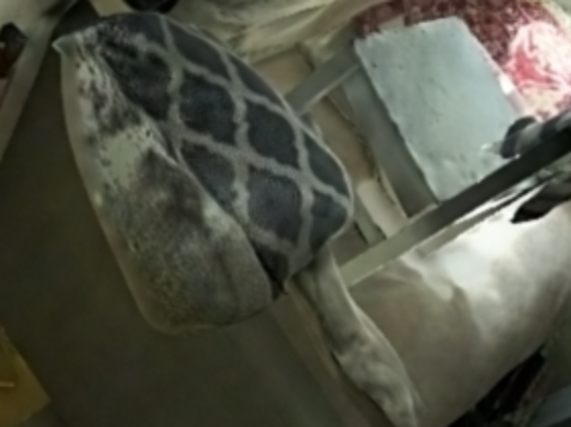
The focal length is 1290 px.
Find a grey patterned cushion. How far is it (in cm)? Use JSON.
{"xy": [202, 118], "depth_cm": 158.1}
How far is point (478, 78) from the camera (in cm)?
192.5
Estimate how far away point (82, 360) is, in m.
1.940
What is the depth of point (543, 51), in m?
2.249
